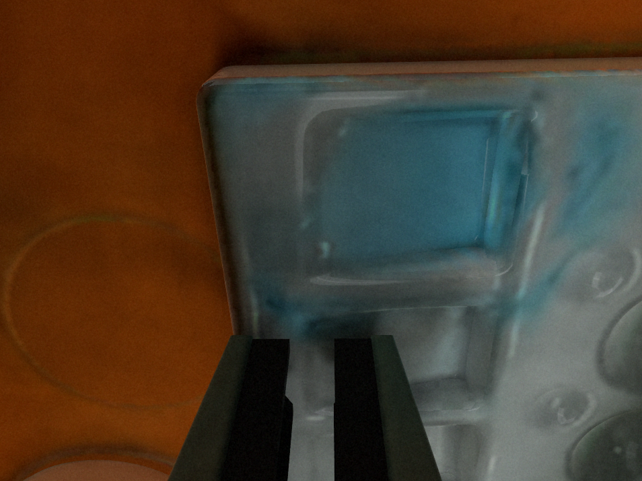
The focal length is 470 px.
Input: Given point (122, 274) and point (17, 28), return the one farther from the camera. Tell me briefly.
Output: From the camera's viewpoint, the farther of point (122, 274) and point (17, 28) is point (122, 274).
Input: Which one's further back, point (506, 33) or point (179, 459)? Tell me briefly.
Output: In this photo, of point (506, 33) and point (179, 459), the more distant one is point (506, 33).
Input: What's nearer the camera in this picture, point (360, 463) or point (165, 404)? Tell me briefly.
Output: Looking at point (360, 463) and point (165, 404), the camera sits closer to point (360, 463).
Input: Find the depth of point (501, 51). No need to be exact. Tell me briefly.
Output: Point (501, 51) sits 10 centimetres from the camera.
